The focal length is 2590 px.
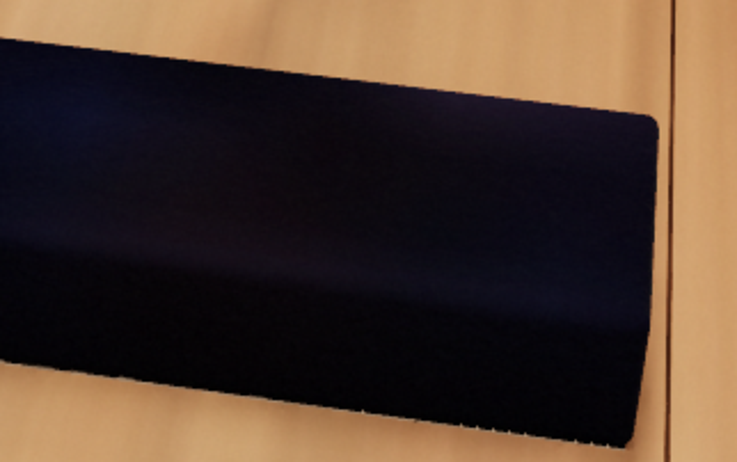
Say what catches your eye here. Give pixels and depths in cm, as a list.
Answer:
- dark blue eraser [355, 229]: 42.2 cm

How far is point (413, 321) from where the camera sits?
41.4 centimetres

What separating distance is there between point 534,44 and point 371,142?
89mm

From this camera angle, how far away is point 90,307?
0.421 meters

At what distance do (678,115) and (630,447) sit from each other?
0.098 m

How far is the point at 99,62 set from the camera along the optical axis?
45.5 cm

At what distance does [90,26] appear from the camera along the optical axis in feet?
1.689

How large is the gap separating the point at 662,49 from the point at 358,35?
0.202ft

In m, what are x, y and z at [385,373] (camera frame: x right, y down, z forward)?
(0.003, 0.023, 0.421)

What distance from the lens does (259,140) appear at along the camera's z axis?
0.440 meters

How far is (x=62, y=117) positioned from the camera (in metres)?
0.441

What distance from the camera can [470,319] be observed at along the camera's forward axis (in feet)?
1.354

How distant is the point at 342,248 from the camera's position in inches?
16.45

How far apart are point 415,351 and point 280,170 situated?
0.040m

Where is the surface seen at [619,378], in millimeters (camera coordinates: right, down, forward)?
(40, 23, 416)
